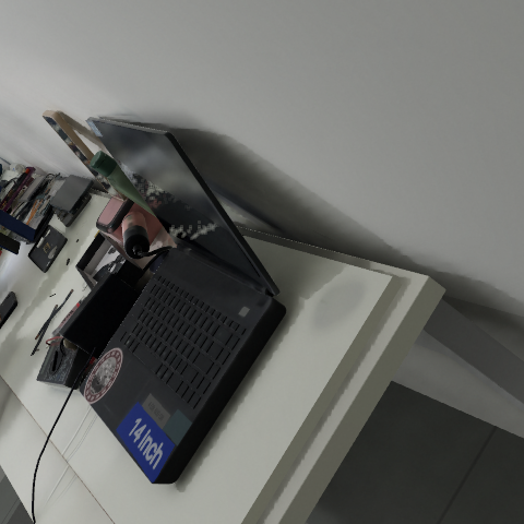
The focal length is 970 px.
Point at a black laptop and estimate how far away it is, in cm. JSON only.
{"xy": [165, 418], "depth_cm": 107.2}
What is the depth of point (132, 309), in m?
1.316
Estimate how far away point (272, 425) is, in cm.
94.8
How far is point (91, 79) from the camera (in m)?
1.074
